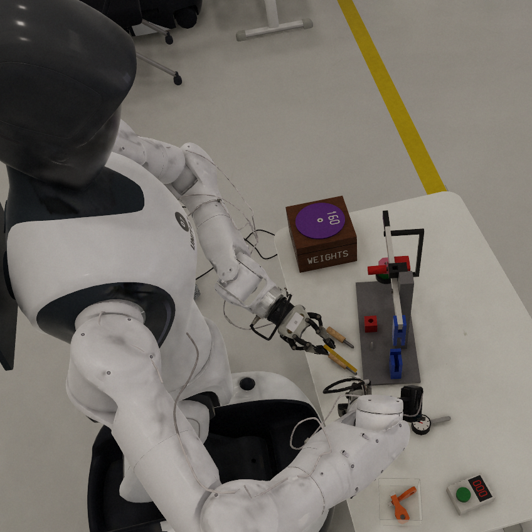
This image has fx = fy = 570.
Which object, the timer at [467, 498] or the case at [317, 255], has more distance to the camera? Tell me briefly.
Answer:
The case, by depth.
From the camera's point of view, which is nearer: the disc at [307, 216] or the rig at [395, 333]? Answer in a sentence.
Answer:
That's the rig.
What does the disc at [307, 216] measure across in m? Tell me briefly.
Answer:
Around 0.14 m across.
